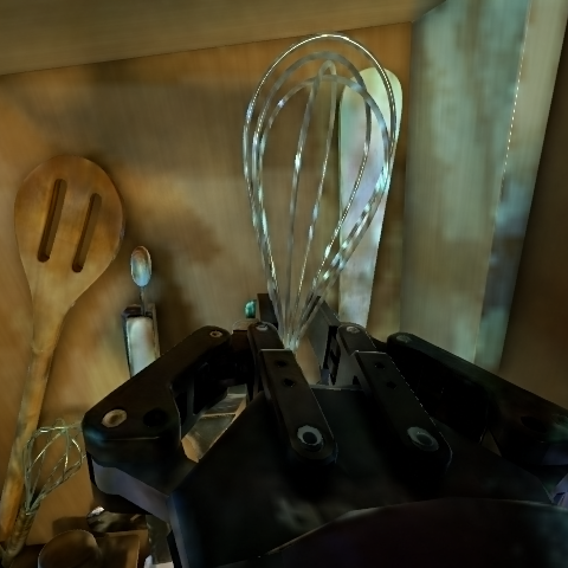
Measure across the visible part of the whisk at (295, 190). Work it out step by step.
Actual span ≈ 5.3 cm
Edge pixels: (246, 181), (378, 205)
Apparent span = sqrt((378 - 246)^2 + (205 - 181)^2) = 134 px
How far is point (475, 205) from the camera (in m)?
0.160
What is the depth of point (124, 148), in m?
0.176
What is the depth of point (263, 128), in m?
0.183
